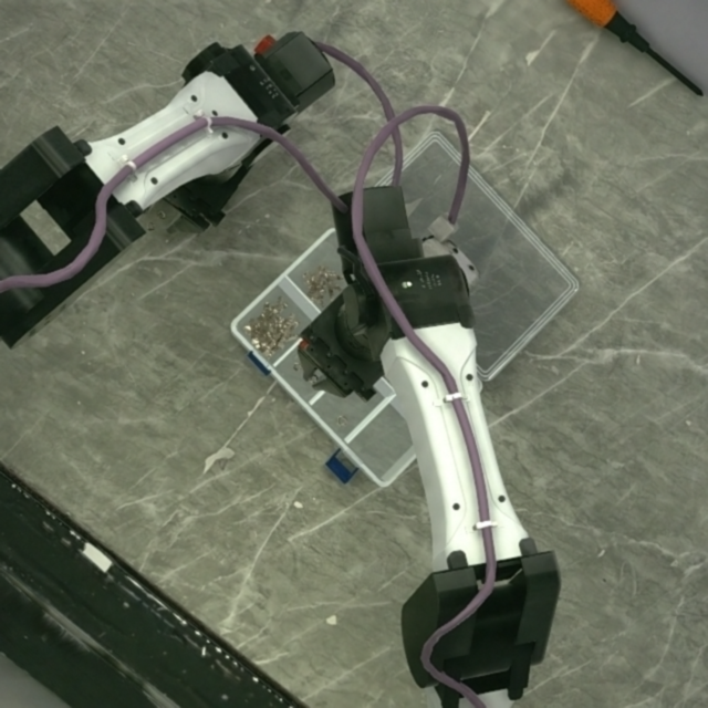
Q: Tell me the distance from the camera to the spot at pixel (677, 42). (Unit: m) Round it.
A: 1.7
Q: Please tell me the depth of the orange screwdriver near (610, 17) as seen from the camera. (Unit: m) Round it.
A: 1.7
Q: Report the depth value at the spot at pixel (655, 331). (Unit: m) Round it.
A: 1.7
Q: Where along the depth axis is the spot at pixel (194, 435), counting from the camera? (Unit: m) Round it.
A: 1.6
